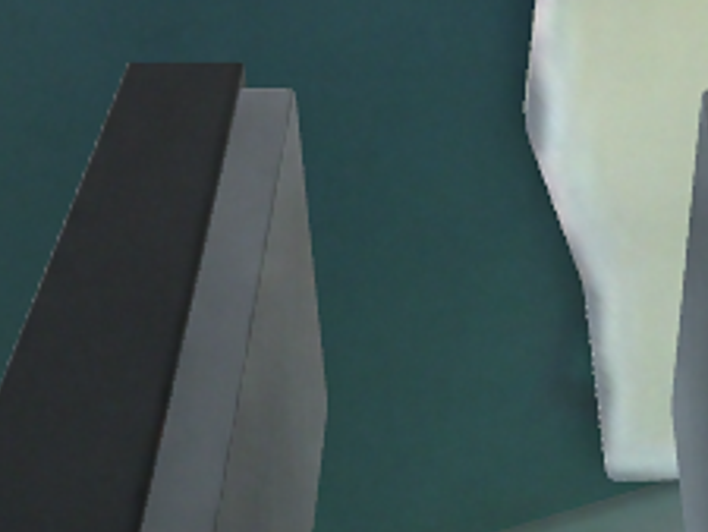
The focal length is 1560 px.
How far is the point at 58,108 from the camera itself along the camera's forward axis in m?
0.15

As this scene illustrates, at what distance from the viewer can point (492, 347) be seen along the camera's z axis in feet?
0.57

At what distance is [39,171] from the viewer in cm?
15.9

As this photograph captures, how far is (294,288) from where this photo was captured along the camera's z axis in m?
0.09

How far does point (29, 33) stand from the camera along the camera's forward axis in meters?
0.15

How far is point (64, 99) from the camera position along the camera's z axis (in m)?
0.15

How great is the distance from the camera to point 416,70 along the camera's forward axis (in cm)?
15.0

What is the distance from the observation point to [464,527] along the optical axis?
0.633ft

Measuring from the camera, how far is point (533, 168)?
15.8cm

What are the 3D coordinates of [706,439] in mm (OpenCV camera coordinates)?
(20, 10, 86)

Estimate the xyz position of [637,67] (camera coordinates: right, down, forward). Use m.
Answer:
(0.027, -0.019, 0.147)
